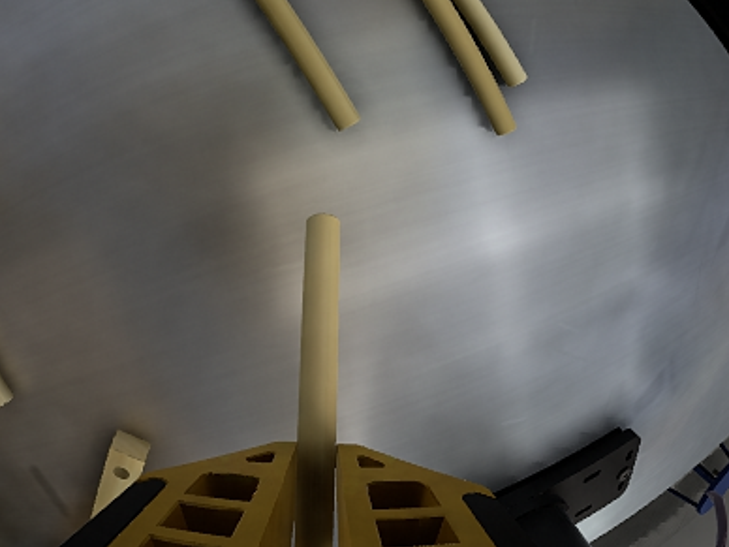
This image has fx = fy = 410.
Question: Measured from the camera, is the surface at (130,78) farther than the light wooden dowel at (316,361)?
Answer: Yes.

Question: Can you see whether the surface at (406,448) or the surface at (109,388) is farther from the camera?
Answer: The surface at (406,448).

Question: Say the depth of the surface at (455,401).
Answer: That's 18.8 centimetres.

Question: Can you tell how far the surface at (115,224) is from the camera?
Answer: That's 13.0 centimetres.

